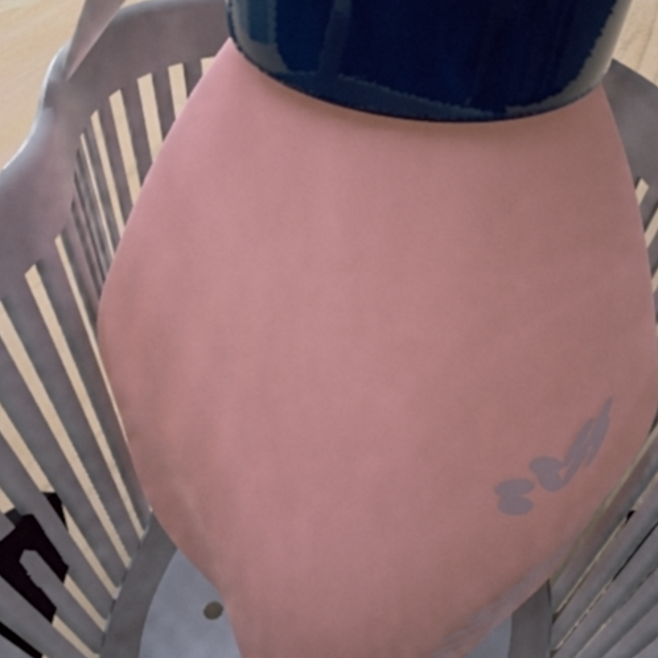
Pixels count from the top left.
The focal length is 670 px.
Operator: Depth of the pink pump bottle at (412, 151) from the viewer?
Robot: About 5.5 centimeters
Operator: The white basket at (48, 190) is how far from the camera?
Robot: About 8.7 centimeters
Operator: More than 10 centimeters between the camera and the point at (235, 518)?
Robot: No
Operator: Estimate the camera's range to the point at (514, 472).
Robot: About 7.0 centimeters
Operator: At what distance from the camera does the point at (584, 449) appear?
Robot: About 7.6 centimeters
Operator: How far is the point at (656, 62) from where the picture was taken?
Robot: About 33.4 centimeters
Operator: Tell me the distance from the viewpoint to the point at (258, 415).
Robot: About 6.5 centimeters
